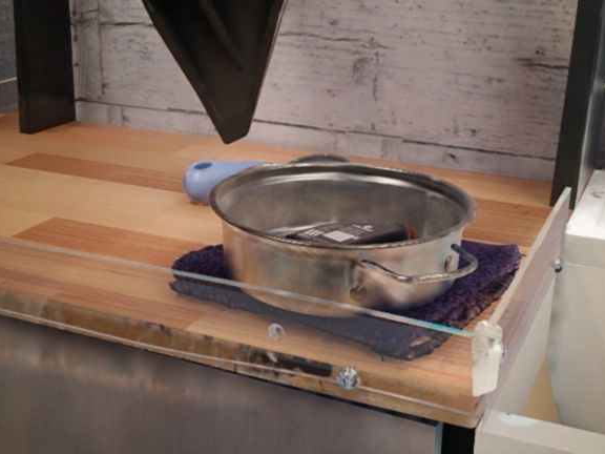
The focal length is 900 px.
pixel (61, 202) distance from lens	0.434 m.
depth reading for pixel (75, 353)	0.343 m.
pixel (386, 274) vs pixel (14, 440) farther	Pixel (14, 440).
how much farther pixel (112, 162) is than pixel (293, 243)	0.217 m.
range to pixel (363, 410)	0.292 m.
